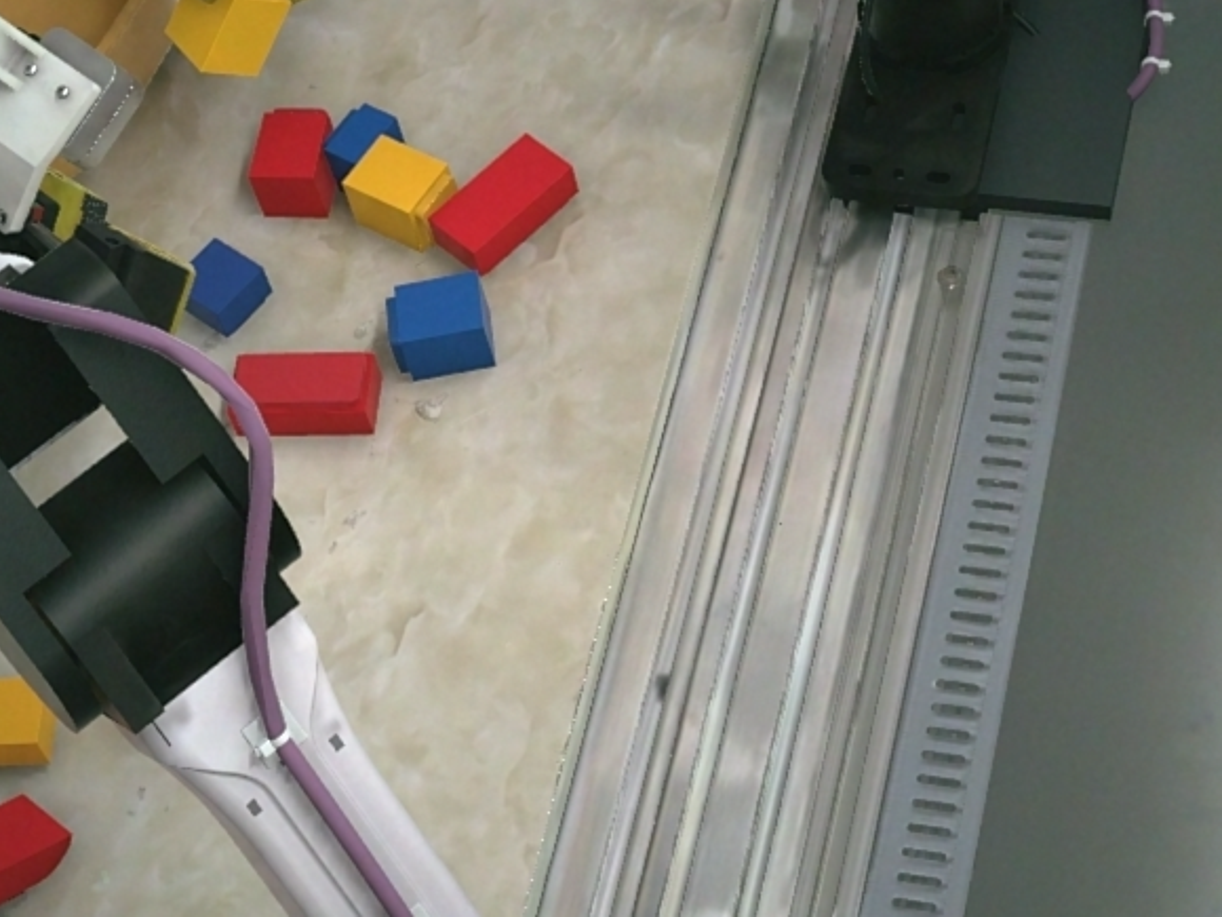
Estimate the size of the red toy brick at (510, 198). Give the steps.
True span ≈ 6.8 cm
Edges: (448, 253), (559, 156)
Span in pixels = √((559 − 448)² + (253 − 156)²) = 147 px
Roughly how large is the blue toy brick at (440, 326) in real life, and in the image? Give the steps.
True span ≈ 4.6 cm
Edges: (389, 336), (490, 317)
Span in pixels = √((490 − 389)² + (336 − 317)²) = 103 px
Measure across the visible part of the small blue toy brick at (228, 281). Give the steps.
True span ≈ 3.7 cm
Edges: (202, 322), (245, 255)
Span in pixels = √((245 − 202)² + (322 − 255)²) = 80 px
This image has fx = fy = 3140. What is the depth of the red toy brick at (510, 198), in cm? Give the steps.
Depth = focal length × true span / span in pixels = 3140 × 6.8 / 147 = 145.3 cm
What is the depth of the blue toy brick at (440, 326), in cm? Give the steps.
Depth = focal length × true span / span in pixels = 3140 × 4.6 / 103 = 140.2 cm
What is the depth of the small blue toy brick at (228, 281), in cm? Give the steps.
Depth = focal length × true span / span in pixels = 3140 × 3.7 / 80 = 145.2 cm
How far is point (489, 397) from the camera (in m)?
1.402
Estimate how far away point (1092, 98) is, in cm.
142.1
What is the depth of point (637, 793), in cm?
131.1
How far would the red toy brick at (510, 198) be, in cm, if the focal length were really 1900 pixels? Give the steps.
Depth = focal length × true span / span in pixels = 1900 × 6.8 / 147 = 87.9 cm
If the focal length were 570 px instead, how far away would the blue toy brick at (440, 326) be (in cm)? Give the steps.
Depth = focal length × true span / span in pixels = 570 × 4.6 / 103 = 25.5 cm
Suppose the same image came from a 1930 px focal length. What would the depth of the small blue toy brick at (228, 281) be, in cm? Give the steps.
Depth = focal length × true span / span in pixels = 1930 × 3.7 / 80 = 89.3 cm
